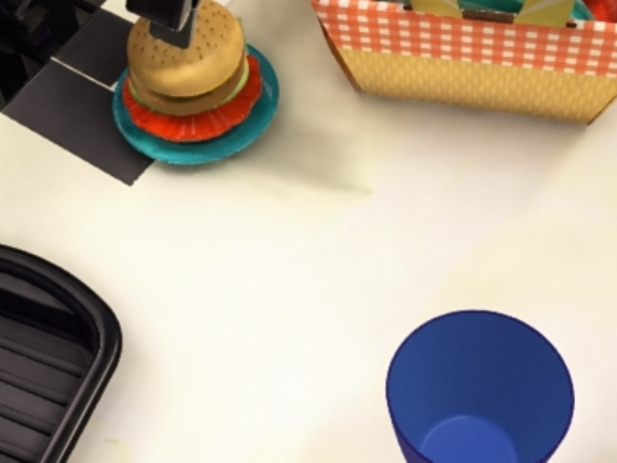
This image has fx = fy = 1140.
Operator: Find the distance between the spot at pixel [569, 93] and the blue cup @ [475, 447]. In metres, please. Format: JSON
Robot: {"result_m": 0.203}
Operator: what is the distance from camera to the spot at pixel [60, 316] minus the distance to the spot at pixel [149, 16]
In metres, please. Format: JSON
Robot: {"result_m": 0.078}
Operator: How distant is the spot at pixel [140, 89] from the spot at pixel [361, 388], in metres? Format: JSON
Robot: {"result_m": 0.206}
Operator: From the camera, how far is the blue cup @ [475, 447], in metres? Format: JSON
Robot: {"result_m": 0.552}
Operator: Using depth, how far is the spot at pixel [274, 339] from the spot at pixel [60, 316], in metres? Format: JSON
Robot: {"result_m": 0.112}
Operator: Tell me the distance from the camera to the spot at pixel [347, 38]. In metres, please. Format: JSON
Robot: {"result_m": 0.617}
Operator: What's the distance to the spot at pixel [569, 93] from the camera position, in metres? Format: JSON
Robot: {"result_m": 0.629}
Operator: How far back from the lens is the spot at pixel [361, 388], in metres? Format: JSON
Robot: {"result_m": 0.574}
